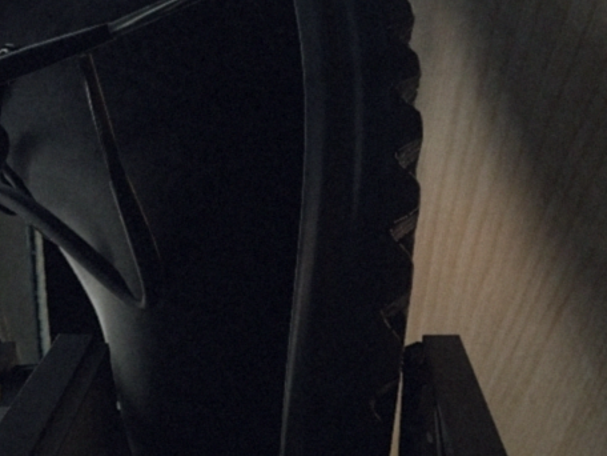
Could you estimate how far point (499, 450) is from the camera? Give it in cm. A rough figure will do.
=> 12
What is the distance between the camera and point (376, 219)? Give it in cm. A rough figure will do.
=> 13
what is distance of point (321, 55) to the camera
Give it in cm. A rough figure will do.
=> 14
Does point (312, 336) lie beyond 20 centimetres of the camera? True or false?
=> false
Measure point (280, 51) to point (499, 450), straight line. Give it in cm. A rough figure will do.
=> 7
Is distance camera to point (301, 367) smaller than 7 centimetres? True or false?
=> false
